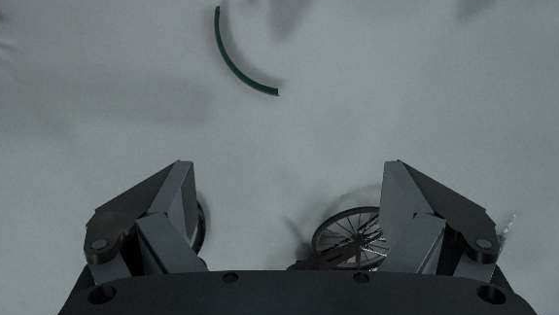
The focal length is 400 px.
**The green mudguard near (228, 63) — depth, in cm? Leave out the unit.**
19.7

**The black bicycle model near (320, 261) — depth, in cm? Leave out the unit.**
28.5

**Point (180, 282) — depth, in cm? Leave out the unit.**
7.4

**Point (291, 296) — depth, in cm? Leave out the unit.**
7.0

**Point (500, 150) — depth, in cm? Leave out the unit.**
26.5

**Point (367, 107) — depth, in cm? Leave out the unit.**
23.3

